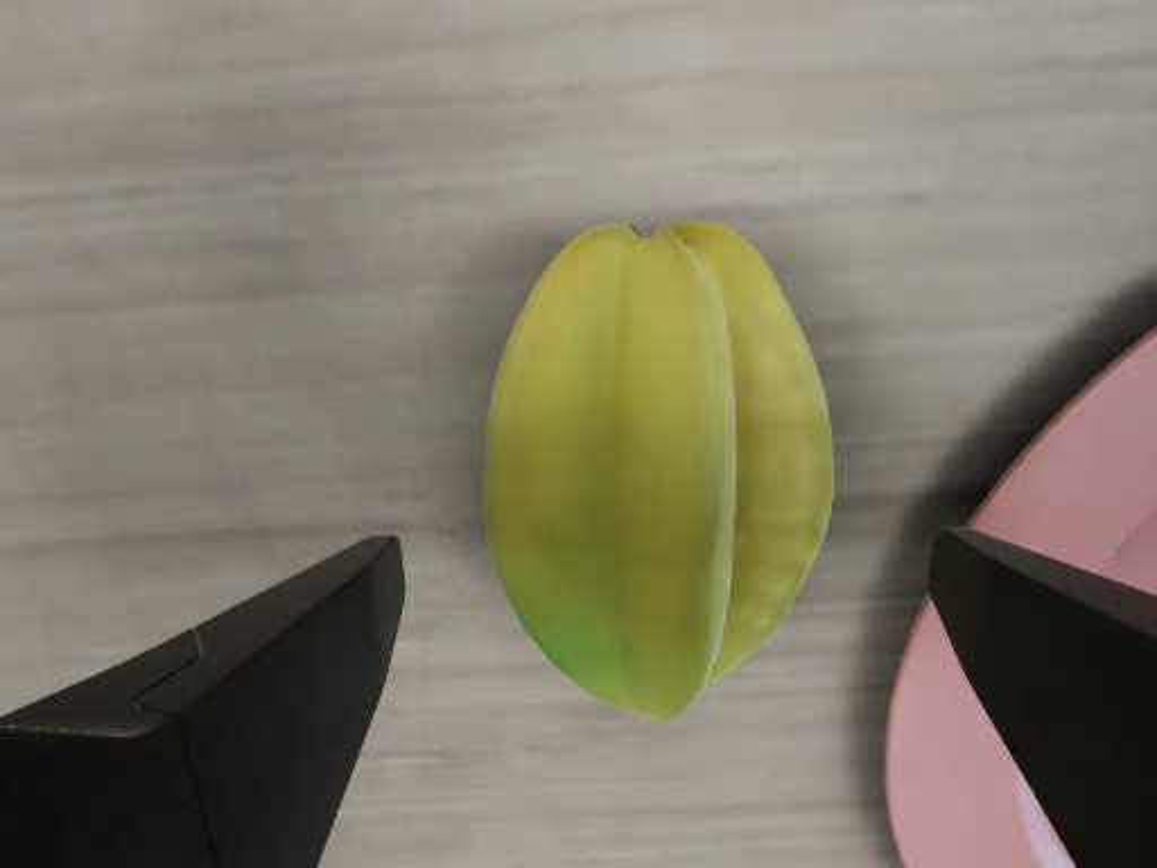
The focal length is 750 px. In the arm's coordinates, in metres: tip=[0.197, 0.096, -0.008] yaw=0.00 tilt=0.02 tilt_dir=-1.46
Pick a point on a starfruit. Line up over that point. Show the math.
Starfruit: pixel (620, 428)
Going straight down, the gripper lands at: (661, 552)
Gap right in the image ~ -0.006 m
Gap up in the image ~ 0.019 m
Image right, in the arm's axes = (cos(yaw), sin(yaw)) = (cos(0.00), sin(0.00)) = (1.000, 0.000)
Image up, in the arm's axes = (-sin(yaw), cos(yaw)) = (0.000, 1.000)
Move = gap right * image right + gap up * image up = -0.006 * (1.000, 0.000) + 0.019 * (0.000, 1.000) = (-0.006, 0.019) m
Target = tip + move = (0.197, 0.096) + (-0.006, 0.019) = (0.191, 0.115) m
Length of the move = sqrt((-0.006)**2 + 0.019**2) = 0.01992 m
Lined up already (within 0.02 m)? 0.01992 < 0.02, so yes
